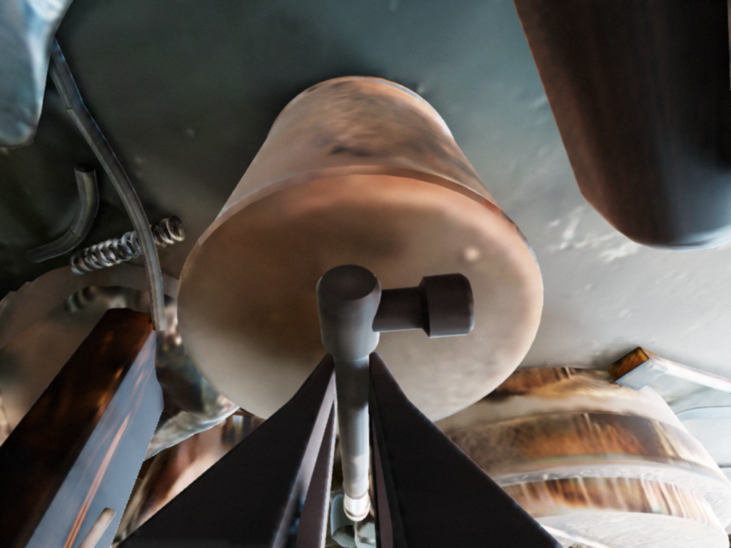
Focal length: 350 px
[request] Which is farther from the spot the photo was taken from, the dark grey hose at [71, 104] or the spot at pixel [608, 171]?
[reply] the dark grey hose at [71, 104]
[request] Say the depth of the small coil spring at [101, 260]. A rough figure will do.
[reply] 23 cm
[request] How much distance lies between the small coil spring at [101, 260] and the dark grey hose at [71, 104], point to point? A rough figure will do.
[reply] 10 cm
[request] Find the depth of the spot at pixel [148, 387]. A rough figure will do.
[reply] 25 cm
